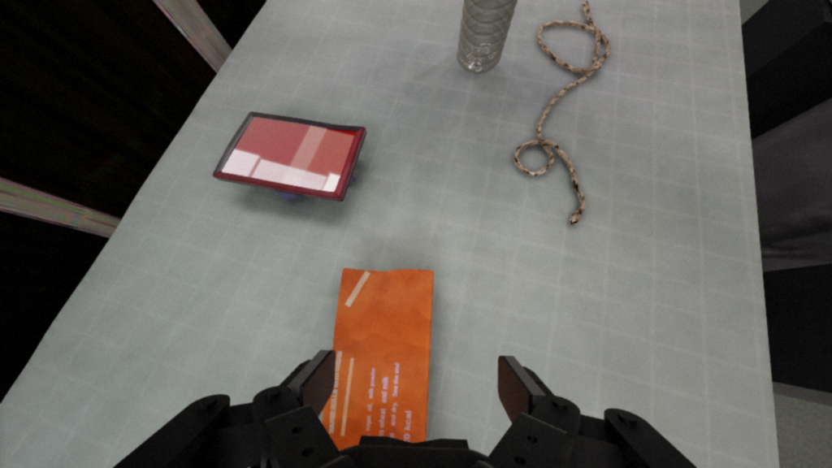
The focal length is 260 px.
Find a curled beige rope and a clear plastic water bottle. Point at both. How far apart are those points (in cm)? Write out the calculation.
Curled beige rope: pixel (546, 148), depth ~ 31.1 cm
Clear plastic water bottle: pixel (481, 41), depth ~ 30.6 cm
Gap in the image plane ~ 14.9 cm
Depth gap = 31.1 - 30.6 = 0.5 cm
Distance = sqrt(gap in the image plane**2 + depth gap**2) = sqrt(14.9**2 + 0.5**2) = 14.9 cm
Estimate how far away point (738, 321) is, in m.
0.252
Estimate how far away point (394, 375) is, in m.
0.205
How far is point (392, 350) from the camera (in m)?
0.211
